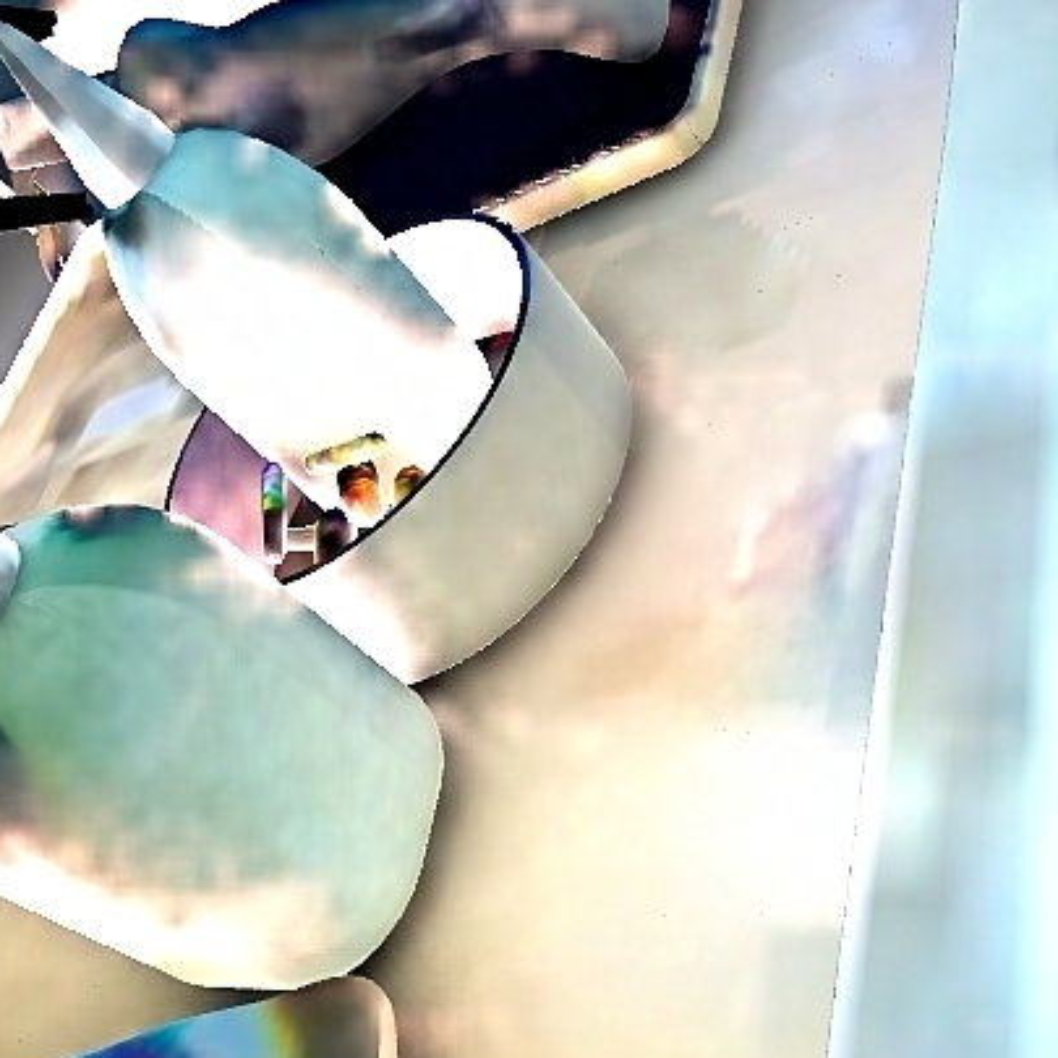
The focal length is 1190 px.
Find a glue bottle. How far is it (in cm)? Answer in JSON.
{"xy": [144, 690], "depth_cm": 14.6}
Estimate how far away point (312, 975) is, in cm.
17.7
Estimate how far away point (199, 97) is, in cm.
32.8
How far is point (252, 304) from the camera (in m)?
0.198
